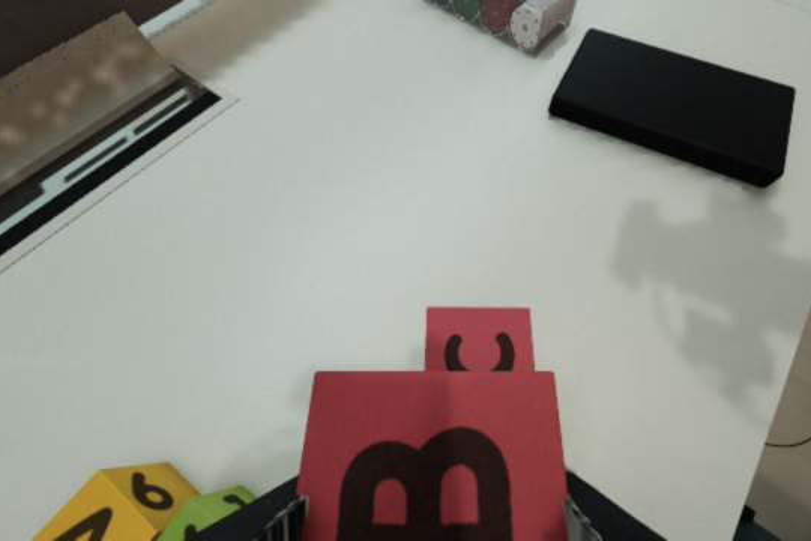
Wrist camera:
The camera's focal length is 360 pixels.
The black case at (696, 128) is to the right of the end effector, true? yes
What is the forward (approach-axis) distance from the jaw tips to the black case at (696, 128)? It's 244 mm.
